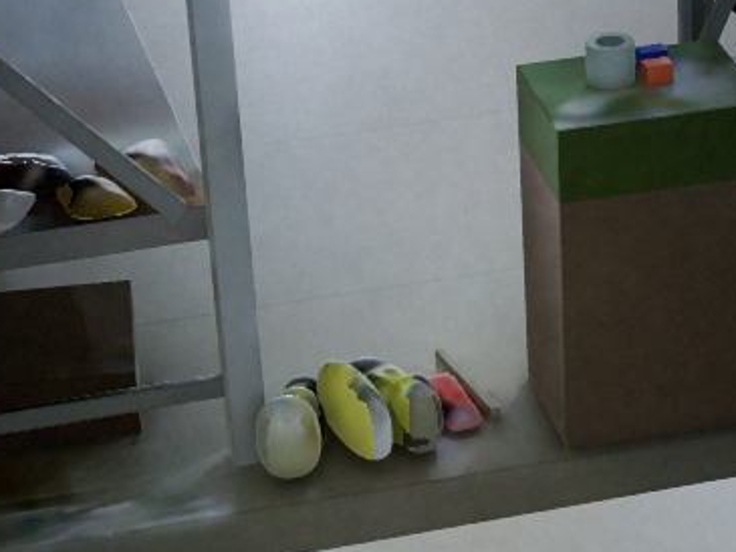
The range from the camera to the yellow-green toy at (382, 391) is 4.34 m.
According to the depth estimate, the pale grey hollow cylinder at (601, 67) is 4.17 m from the camera.
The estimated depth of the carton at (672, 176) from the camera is 4.14 m.
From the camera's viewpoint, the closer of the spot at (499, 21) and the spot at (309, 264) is the spot at (309, 264).
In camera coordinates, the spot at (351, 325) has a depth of 4.68 m.
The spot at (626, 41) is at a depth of 4.18 m.
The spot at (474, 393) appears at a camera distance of 4.44 m.
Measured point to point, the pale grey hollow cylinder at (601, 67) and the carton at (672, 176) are 0.18 m apart.
